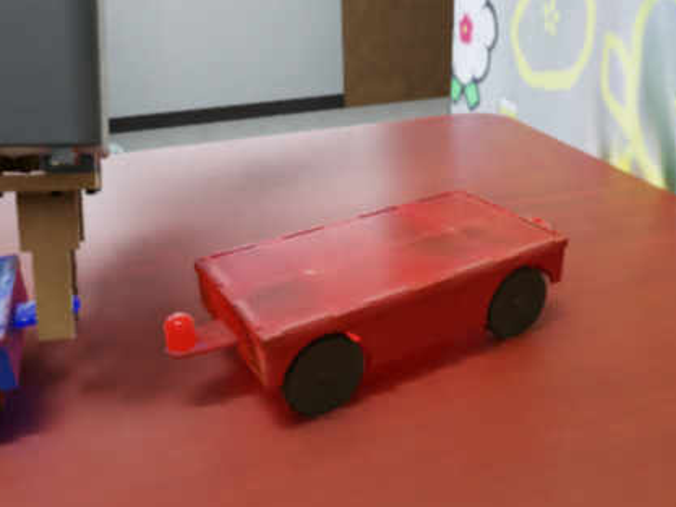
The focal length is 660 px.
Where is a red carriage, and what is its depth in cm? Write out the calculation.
Pixel: (482, 276)
Edges: (178, 358), (563, 255)
Size in the image = sqrt((563 - 178)**2 + (358 - 255)**2) = 399 px
Physical size ~ 17.1 cm
Depth = focal length * physical size / size in the image = 660 * 17.1 / 399 = 28.3 cm
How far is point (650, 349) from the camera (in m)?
0.29
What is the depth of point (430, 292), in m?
0.26
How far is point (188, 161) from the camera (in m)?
0.56
